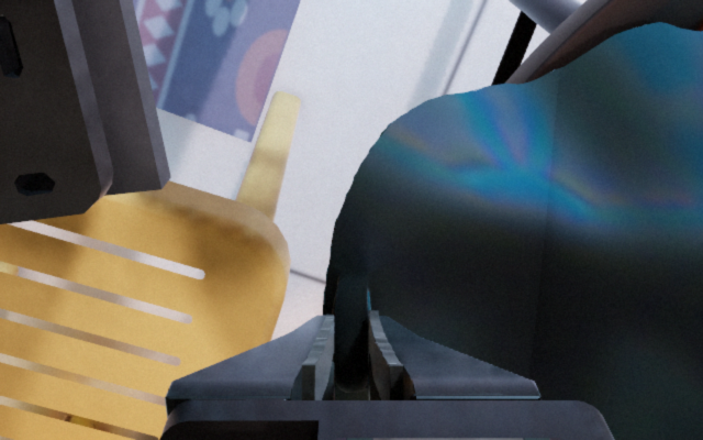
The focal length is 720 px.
Give the lateral move that would center the gripper on the plastic stool located at (245, 252). (in centimeters)
7.5 cm to the left
Approach-axis distance from fingertips to the plastic stool located at (245, 252), please. (in centimeters)
28.7 cm
